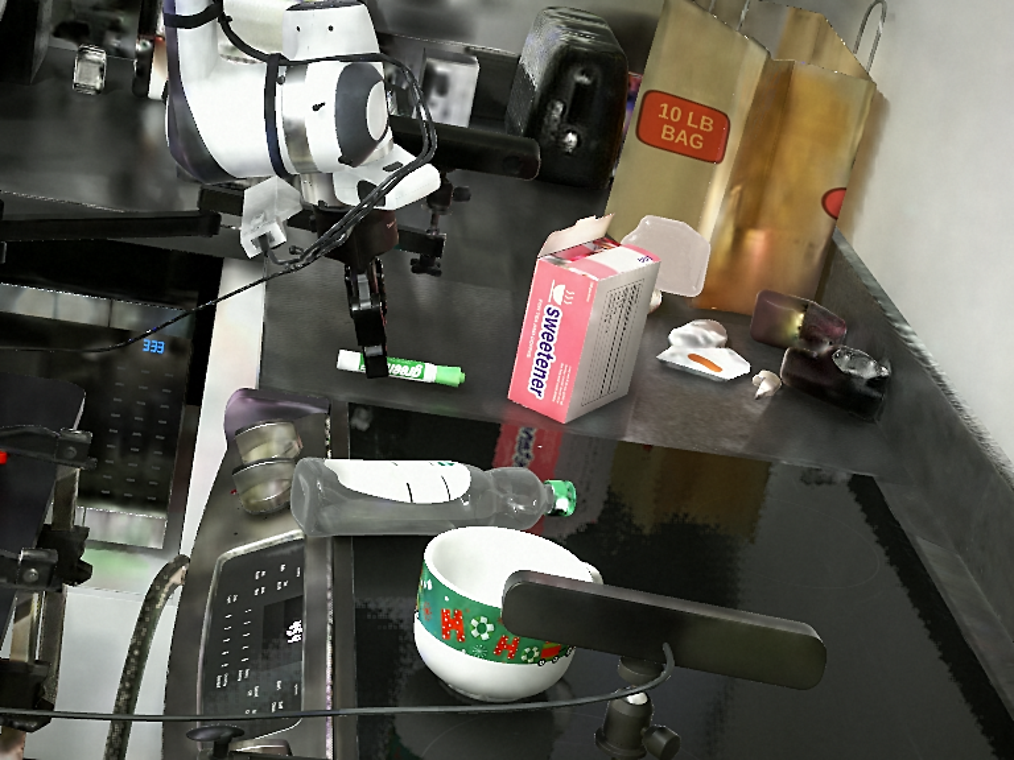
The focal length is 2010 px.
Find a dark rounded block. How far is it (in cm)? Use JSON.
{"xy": [850, 376], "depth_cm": 206.4}
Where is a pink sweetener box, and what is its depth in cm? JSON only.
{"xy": [582, 362], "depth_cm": 190.5}
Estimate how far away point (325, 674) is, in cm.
140.9
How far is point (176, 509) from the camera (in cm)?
270.4
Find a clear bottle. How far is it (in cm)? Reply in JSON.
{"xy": [370, 509], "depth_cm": 157.5}
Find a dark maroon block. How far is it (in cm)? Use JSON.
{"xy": [783, 312], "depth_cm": 221.0}
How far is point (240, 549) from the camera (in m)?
1.627
